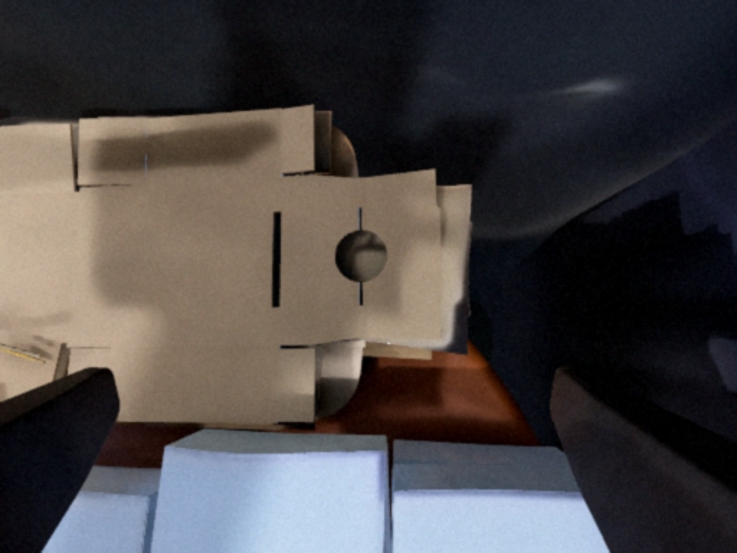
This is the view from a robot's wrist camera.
**Compute the depth of the spot at pixel (295, 409) in camera coordinates. (Unit: cm) Roughly is fine. Spell it out.**
seventeen centimetres

**Do you think the spot at pixel (256, 234) or the spot at pixel (410, 157) is closer to the camera?**
the spot at pixel (256, 234)

**Judge whether the cardboard blank located at (202, 321) lies more than 10 centimetres away from the camera. (Y/N)**
Y

**From this vantage point, how far off is the spot at pixel (140, 3), in cm? Roughly is fine. Spell it out.**
nineteen centimetres

**Give the depth of the spot at pixel (647, 477) relative to the camera. (Unit: cm) Roughly is fine. Spell it out.**
six centimetres

**Depth of the spot at pixel (433, 162) from the viewer, in cm? Roughly is fine. Spell it out.**
thirty-five centimetres

